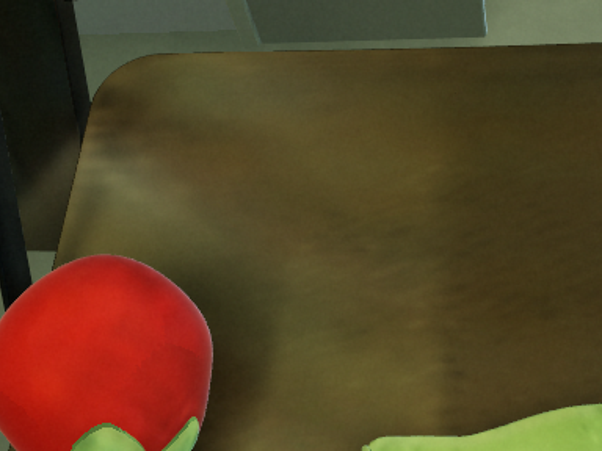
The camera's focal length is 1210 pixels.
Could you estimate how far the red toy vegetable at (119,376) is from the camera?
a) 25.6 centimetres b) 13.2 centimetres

a

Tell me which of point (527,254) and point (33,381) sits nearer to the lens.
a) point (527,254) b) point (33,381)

b

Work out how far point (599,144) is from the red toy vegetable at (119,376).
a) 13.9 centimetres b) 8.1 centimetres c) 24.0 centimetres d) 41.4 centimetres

a

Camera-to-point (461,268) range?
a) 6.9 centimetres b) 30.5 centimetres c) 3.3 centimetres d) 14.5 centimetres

b

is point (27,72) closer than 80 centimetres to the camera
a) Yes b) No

a

